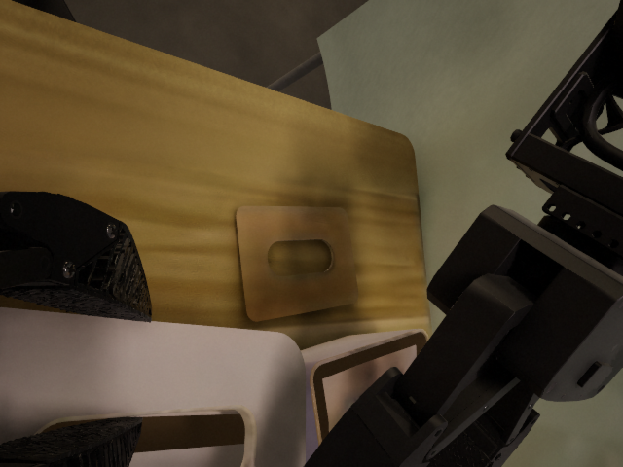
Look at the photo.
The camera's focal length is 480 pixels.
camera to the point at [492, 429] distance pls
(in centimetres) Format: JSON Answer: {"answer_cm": 23}
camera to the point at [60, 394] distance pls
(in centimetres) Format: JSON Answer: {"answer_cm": 16}
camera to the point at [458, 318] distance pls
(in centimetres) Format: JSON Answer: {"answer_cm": 16}
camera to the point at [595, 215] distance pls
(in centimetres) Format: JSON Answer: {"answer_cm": 17}
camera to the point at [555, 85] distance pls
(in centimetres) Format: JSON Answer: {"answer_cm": 49}
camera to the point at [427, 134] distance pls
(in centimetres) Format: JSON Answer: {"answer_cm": 61}
